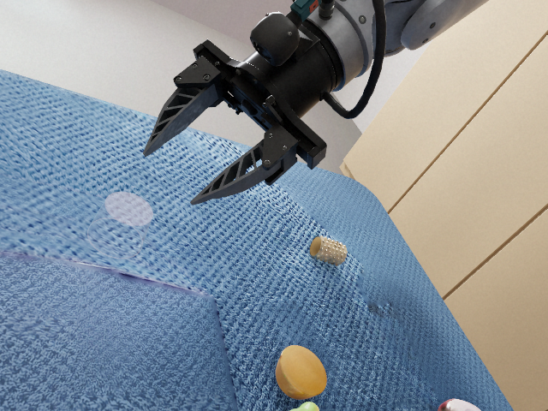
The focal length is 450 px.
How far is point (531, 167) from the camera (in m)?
1.695
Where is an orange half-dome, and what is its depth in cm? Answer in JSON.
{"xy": [292, 371], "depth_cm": 32.1}
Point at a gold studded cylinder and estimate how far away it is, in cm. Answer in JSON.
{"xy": [335, 251], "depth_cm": 46.5}
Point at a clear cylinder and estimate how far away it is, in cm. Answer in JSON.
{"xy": [116, 240], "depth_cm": 32.8}
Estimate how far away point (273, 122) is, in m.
0.344
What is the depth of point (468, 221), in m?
1.868
